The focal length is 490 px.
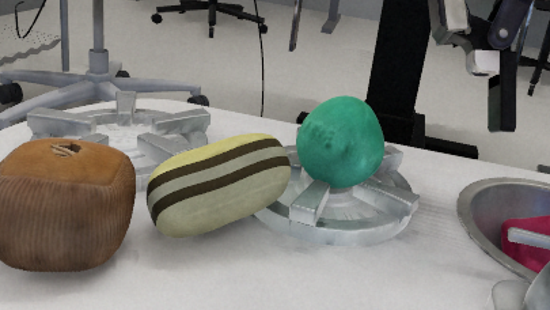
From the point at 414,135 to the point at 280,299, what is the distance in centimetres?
113.8

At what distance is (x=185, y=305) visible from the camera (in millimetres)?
271

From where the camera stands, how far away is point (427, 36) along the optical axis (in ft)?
2.054

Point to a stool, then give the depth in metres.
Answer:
[82,89], 1.443 metres

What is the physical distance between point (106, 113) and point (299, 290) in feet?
0.848

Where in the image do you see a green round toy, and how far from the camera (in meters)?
(332, 129), 0.335 meters

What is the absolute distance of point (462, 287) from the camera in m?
0.296

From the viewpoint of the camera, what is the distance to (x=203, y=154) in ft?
1.003

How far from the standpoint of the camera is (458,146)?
5.037 feet

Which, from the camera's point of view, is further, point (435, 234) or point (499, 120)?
point (435, 234)

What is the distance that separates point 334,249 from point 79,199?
0.153 metres

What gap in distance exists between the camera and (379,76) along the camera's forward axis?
0.669m

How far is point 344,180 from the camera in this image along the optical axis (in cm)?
34.2

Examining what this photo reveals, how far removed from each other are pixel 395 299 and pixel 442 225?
0.315 feet

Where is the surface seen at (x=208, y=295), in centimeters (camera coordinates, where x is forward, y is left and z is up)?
(27.8, 3.4, -7.4)

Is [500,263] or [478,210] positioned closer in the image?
[500,263]

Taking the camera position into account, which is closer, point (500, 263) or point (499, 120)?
point (499, 120)

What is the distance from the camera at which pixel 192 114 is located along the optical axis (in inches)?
16.97

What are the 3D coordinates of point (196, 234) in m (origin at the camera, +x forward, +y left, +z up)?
(0.317, 0.046, -0.048)

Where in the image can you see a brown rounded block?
(80, 226)
